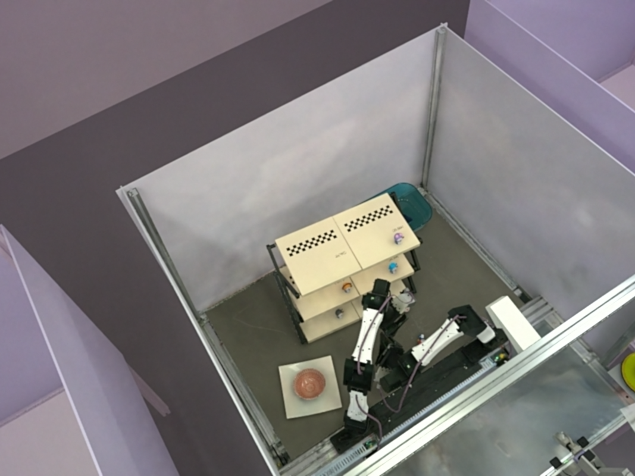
distance from camera to the spot at pixel (244, 350): 2.40 m
lens-to-spot at pixel (491, 266) distance: 2.56 m
the spot at pixel (424, 194) depth value: 2.78 m
the spot at pixel (493, 273) or the spot at pixel (386, 364) in front: The spot at pixel (386, 364)
depth to the spot at pixel (261, 319): 2.47 m
camera range to the spot at pixel (439, 265): 2.55 m
the spot at pixel (424, 194) distance from the spot at pixel (386, 364): 0.95 m
